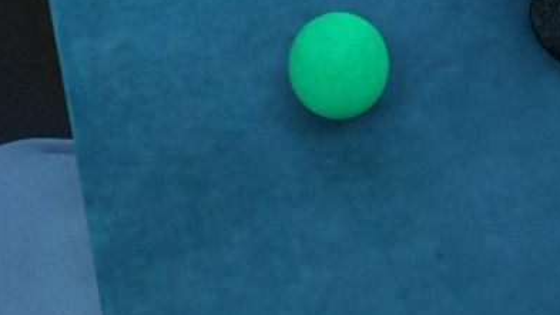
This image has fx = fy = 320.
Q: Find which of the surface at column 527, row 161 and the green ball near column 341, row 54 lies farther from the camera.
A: The surface at column 527, row 161
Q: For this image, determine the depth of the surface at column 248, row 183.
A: ~192 mm
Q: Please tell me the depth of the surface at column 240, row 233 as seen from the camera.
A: ~183 mm
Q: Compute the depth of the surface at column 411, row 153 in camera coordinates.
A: ~185 mm
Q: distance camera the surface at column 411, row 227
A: ~171 mm
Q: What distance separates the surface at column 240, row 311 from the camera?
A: ~170 mm
